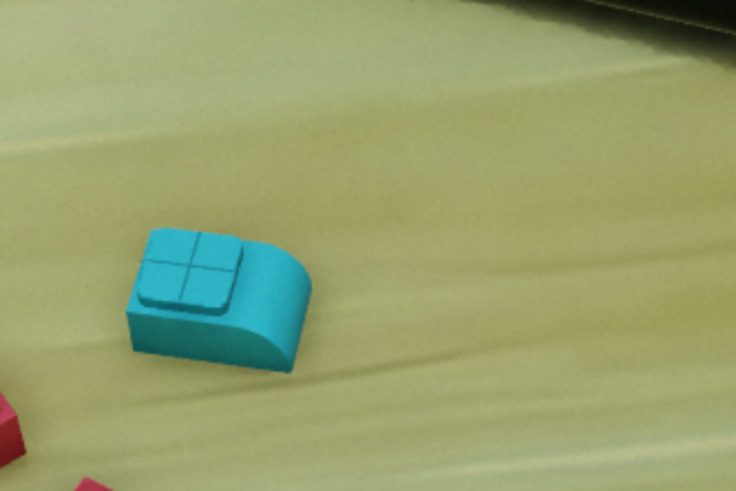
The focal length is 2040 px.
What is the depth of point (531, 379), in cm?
57.5
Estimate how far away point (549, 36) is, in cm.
66.0
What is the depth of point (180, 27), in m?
0.685
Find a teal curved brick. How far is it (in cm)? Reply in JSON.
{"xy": [244, 310], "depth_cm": 58.0}
